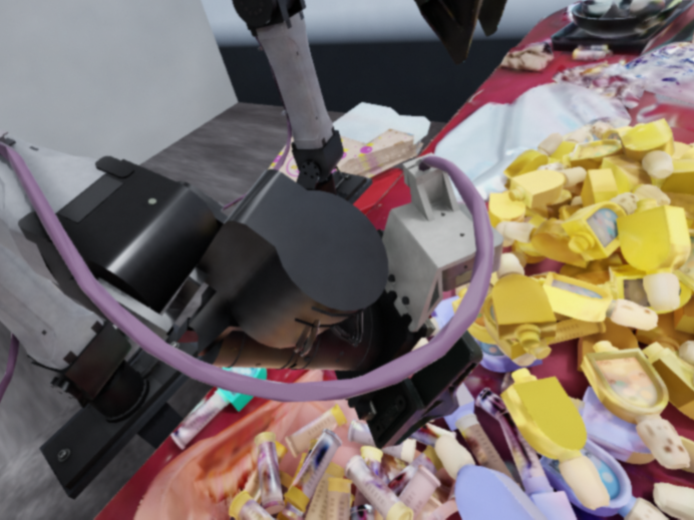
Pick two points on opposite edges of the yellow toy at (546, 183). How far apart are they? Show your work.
Physical size: about 5.3 cm
Edge pixels: (542, 169), (553, 201)
Size in the image = sqrt((553 - 542)^2 + (201 - 169)^2) = 34 px
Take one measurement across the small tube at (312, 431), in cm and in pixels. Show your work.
Physical size: about 6.9 cm
Edge pixels: (288, 448), (342, 413)
Size in the image = sqrt((342 - 288)^2 + (448 - 413)^2) = 64 px
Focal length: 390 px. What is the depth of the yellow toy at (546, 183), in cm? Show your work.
Distance from the camera = focal length * physical size / size in the image = 390 * 5.3 / 34 = 60.8 cm
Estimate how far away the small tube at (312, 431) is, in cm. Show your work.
Distance from the camera = focal length * physical size / size in the image = 390 * 6.9 / 64 = 42.0 cm
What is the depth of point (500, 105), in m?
0.888
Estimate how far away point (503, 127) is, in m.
0.797
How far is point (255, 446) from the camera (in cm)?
42.0
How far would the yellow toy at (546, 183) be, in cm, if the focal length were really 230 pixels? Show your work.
Distance from the camera = focal length * physical size / size in the image = 230 * 5.3 / 34 = 35.9 cm
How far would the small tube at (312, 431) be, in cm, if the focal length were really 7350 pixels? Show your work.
Distance from the camera = focal length * physical size / size in the image = 7350 * 6.9 / 64 = 792.4 cm
